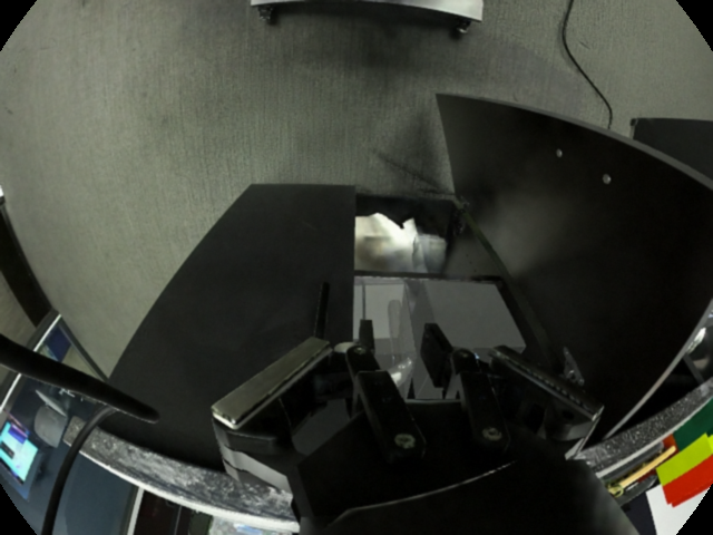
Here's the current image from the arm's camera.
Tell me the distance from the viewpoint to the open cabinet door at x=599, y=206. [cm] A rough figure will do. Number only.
19
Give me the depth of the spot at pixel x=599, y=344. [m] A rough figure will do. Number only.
0.22
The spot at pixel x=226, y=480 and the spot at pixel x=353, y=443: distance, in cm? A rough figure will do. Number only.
21
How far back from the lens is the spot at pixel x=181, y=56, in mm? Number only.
606
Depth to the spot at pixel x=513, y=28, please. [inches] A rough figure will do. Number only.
22
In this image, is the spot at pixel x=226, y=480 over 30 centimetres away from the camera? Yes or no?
no
